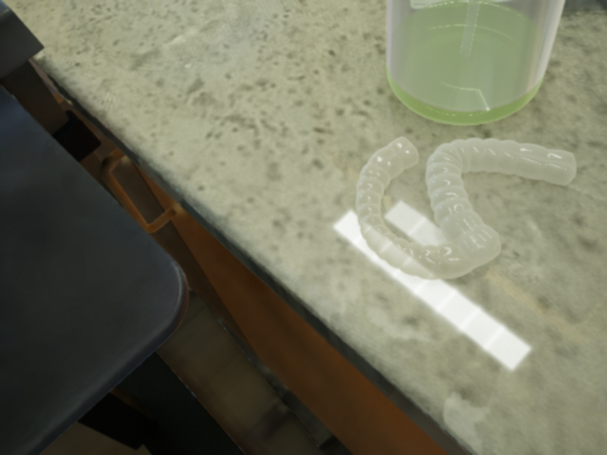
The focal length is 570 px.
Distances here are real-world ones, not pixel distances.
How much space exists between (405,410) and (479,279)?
2.43 inches

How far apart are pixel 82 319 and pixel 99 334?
0.038 ft

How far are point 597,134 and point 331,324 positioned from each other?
151mm

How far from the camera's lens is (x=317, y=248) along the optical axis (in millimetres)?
251

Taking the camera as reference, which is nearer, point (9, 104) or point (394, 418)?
point (9, 104)

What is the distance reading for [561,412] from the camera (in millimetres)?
204

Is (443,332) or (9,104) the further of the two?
(9,104)

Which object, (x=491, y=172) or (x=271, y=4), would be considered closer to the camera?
(x=491, y=172)

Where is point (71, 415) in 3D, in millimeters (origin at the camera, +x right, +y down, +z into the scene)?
(-96, 78, 237)

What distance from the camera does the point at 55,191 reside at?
11.69 inches

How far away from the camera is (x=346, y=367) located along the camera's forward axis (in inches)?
16.10

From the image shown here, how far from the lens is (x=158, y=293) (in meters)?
0.259

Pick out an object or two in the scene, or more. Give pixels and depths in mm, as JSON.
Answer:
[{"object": "dental retainer", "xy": [430, 264], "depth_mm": 230}]

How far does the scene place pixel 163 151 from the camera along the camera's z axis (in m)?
0.291

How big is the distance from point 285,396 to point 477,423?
0.841m

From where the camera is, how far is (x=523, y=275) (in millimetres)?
232

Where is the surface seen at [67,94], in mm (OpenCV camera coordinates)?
(-135, -77, 330)

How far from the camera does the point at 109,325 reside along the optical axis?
254 mm
